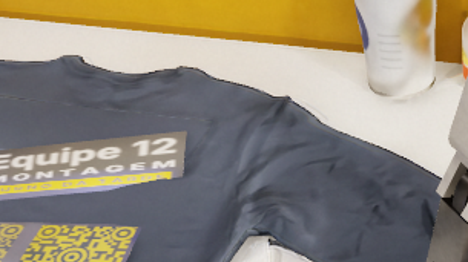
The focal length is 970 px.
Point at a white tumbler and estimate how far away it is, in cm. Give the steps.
Pixel: (393, 74)
Endpoints: (357, 16), (435, 16)
Size in pixels = 435 − 357 = 78 px
True size ≈ 8.4 cm
Distance from the camera = focal length × true size / size in pixels = 970 × 8.4 / 78 = 104.5 cm
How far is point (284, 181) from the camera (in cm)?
100.0
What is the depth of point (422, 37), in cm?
105.4
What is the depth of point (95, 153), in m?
1.058
